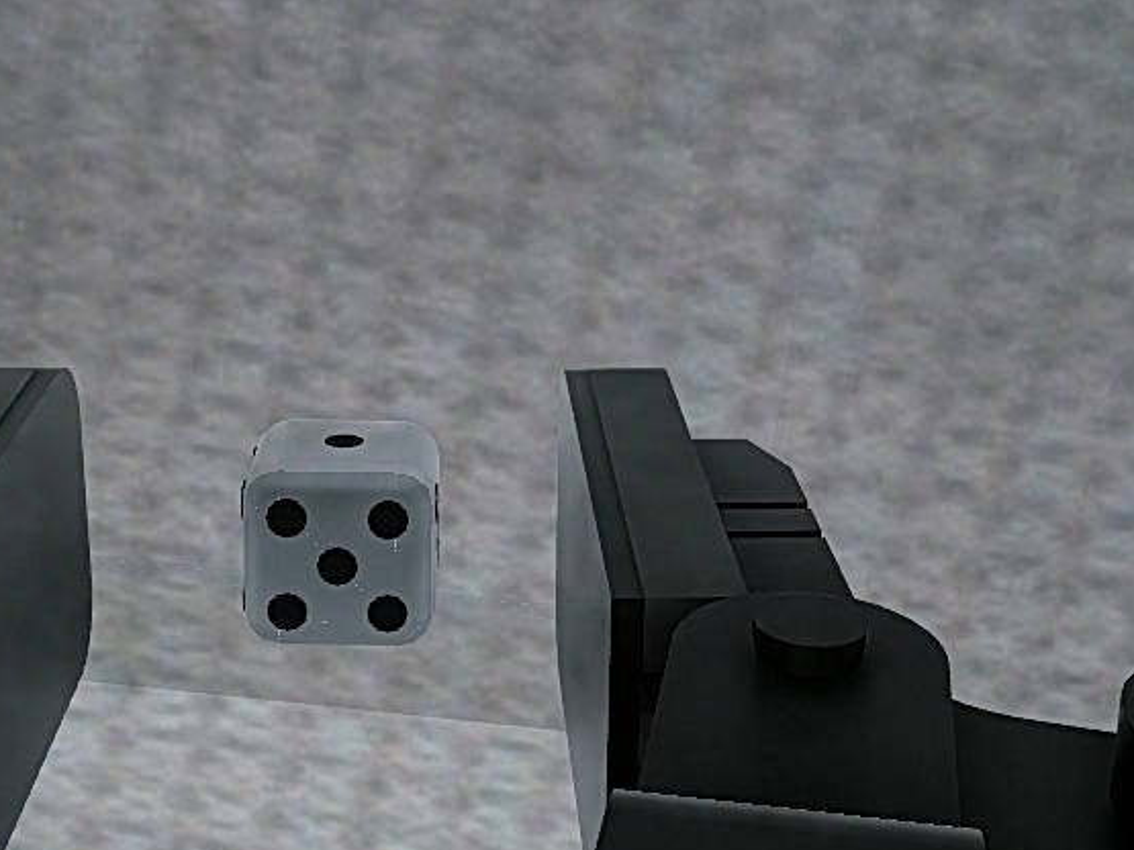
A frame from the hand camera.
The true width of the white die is 15 mm.
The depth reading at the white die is 146 mm.
